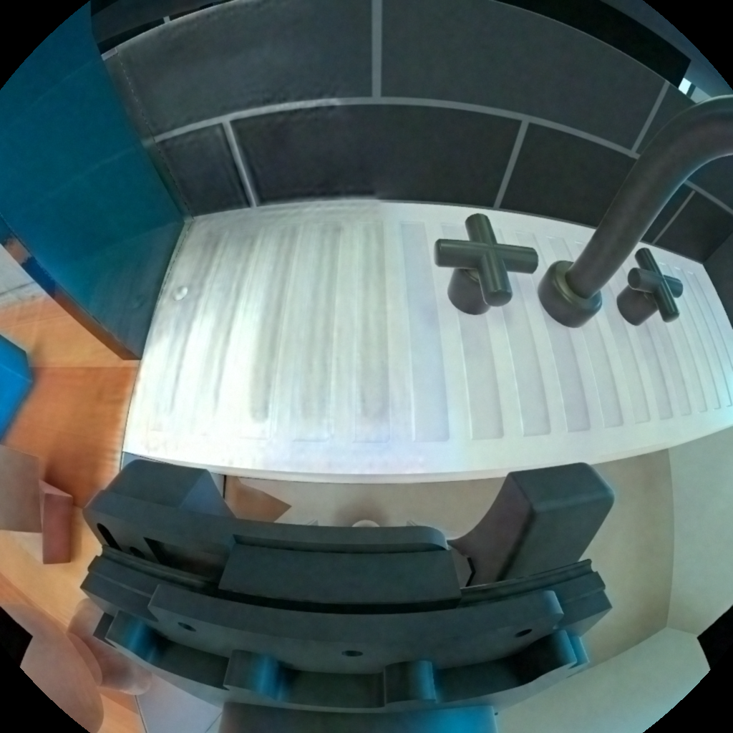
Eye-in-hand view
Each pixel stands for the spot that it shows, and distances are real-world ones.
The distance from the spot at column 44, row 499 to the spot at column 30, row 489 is 0.7cm.
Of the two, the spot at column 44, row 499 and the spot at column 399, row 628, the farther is the spot at column 44, row 499.
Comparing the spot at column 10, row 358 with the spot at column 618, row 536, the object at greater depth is the spot at column 618, row 536.
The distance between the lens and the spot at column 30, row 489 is 6.0cm.
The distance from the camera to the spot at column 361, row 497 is 16.9cm.
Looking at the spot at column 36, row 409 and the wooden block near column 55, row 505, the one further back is the spot at column 36, row 409.
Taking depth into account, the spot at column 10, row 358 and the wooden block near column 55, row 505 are 8.7cm apart.
